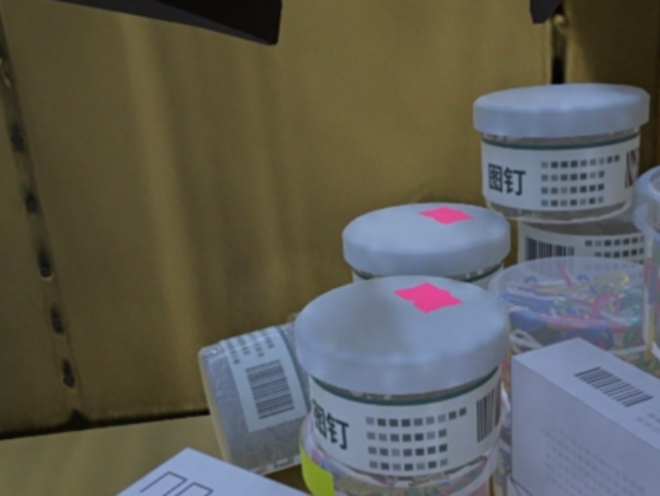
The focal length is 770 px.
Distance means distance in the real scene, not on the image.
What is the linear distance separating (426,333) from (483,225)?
0.256 feet

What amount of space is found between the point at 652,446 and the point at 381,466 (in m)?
0.07

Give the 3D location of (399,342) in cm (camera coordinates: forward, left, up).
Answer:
(19.1, -1.7, -2.4)

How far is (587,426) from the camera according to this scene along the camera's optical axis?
0.17m

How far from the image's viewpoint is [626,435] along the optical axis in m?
0.15

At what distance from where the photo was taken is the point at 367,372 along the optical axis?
18.4 cm

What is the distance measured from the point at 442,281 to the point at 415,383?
0.05 metres

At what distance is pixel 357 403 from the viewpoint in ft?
0.63

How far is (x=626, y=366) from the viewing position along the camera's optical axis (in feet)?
0.58

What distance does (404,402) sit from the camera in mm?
188

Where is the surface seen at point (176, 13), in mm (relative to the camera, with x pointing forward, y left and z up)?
(169, 34, 52)

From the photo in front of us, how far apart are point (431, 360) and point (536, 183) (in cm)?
9.5

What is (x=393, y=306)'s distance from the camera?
21.3 centimetres

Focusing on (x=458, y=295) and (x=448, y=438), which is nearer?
(x=448, y=438)

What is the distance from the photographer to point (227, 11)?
0.18m

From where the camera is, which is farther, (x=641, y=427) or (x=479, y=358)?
(x=479, y=358)

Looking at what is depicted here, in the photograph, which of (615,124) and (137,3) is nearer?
(137,3)
